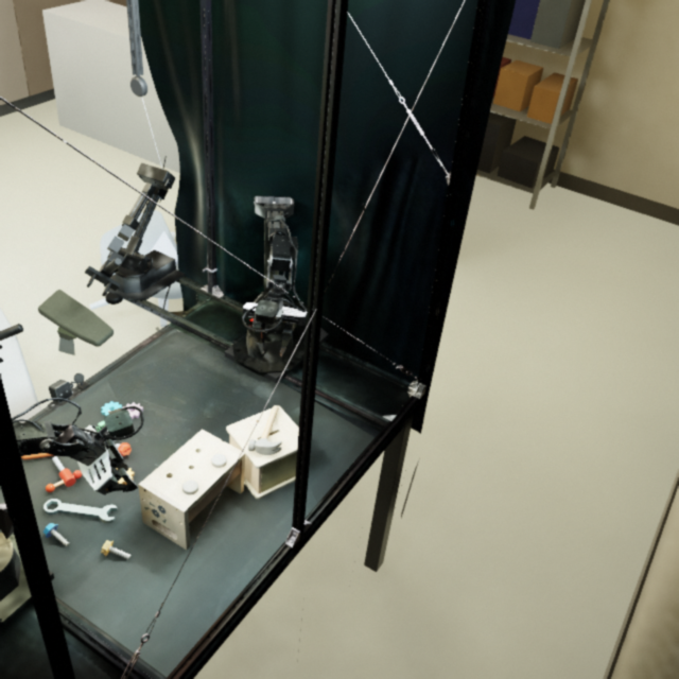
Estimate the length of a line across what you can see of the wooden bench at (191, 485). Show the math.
Physical span ≈ 24.7 cm
Edge pixels: (151, 528), (231, 445)
Apparent span = √((231 - 151)² + (528 - 445)²) = 115 px
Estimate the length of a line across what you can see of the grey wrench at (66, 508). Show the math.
Physical span ≈ 14.5 cm
Edge pixels: (43, 506), (107, 513)
Apparent span = √((107 - 43)² + (513 - 506)²) = 64 px
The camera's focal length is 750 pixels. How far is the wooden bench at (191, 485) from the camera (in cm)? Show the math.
Distance from the camera = focal length · physical span / apparent span = 750 · 24.7 / 115 = 161.1 cm
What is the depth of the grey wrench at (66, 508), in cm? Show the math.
Distance from the camera = focal length · physical span / apparent span = 750 · 14.5 / 64 = 169.9 cm
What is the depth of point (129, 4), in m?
1.772
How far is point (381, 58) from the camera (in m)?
1.675
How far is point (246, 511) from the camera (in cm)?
171.8
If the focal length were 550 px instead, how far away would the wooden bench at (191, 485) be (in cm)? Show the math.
Distance from the camera = focal length · physical span / apparent span = 550 · 24.7 / 115 = 118.1 cm
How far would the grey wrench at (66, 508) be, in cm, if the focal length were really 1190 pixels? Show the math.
Distance from the camera = focal length · physical span / apparent span = 1190 · 14.5 / 64 = 269.6 cm
